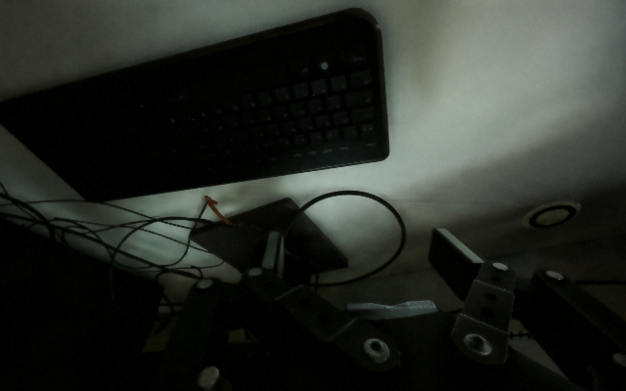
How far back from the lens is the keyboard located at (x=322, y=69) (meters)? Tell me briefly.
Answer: The estimated depth of the keyboard located at (x=322, y=69) from the camera is 0.257 m.
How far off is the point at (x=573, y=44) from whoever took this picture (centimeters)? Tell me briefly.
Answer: Seen from the camera, the point at (x=573, y=44) lies at a depth of 25.0 cm.
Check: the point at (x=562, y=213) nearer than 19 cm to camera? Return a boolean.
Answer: False
